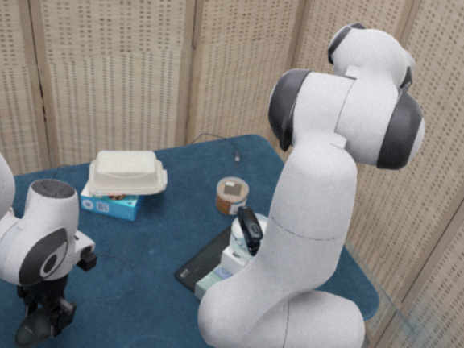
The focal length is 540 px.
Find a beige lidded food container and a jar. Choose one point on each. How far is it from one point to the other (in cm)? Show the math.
Beige lidded food container: pixel (107, 169), depth ~ 132.1 cm
Jar: pixel (225, 209), depth ~ 143.2 cm
Gap across the image ~ 30.3 cm
Depth gap = 143.2 - 132.1 = 11.1 cm
Straight-line distance = sqrt(gap across the image**2 + depth gap**2) = sqrt(30.3**2 + 11.1**2) = 32.3 cm
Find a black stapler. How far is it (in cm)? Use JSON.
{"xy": [255, 236], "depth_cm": 114.2}
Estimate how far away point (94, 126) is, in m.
1.973
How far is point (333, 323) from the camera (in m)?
0.782
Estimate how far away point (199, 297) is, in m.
1.228
